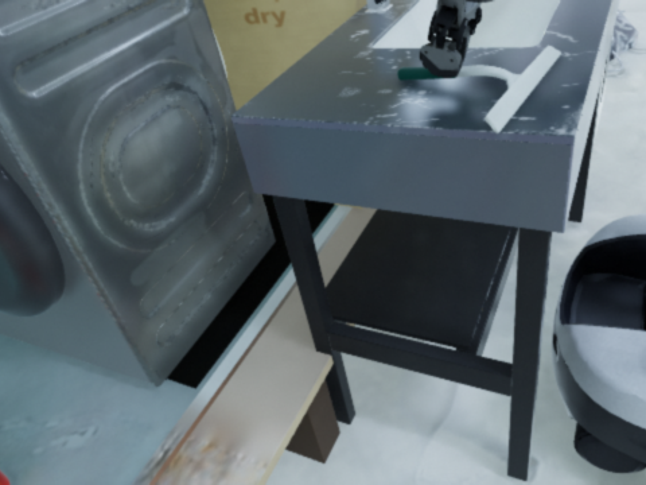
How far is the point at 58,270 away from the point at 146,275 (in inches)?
6.48

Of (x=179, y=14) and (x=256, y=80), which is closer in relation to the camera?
(x=179, y=14)

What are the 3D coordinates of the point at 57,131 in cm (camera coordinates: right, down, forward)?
(-42.6, -17.8, 88.6)

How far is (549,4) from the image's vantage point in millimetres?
1212

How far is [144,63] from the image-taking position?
1025mm

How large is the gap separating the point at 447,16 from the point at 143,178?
64.0 centimetres

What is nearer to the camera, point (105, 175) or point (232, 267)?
point (105, 175)

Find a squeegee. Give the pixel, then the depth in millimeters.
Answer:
(516, 88), 735 millimeters

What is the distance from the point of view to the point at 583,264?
1275 mm

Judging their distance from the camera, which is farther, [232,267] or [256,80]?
[256,80]

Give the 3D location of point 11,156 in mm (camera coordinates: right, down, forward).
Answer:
(-481, -132, 856)

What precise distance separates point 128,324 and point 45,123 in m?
0.410

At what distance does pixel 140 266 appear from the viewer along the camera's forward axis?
3.563ft

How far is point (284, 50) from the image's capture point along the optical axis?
137.1 centimetres

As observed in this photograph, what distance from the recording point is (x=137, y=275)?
108.3 cm

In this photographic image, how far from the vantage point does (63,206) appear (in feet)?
3.004

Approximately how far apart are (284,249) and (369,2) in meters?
0.665

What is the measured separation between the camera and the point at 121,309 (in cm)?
105.8
